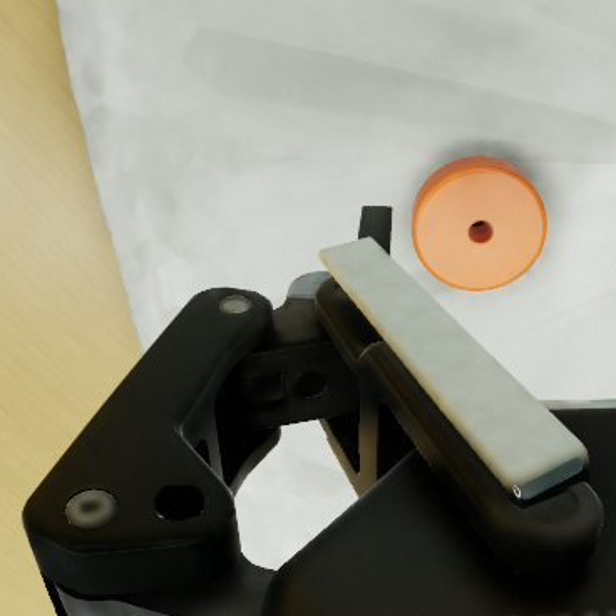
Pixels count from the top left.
- Hey, how wide's the orange ring block at (501, 183)? Answer in centimeters.
- ~3.6 cm
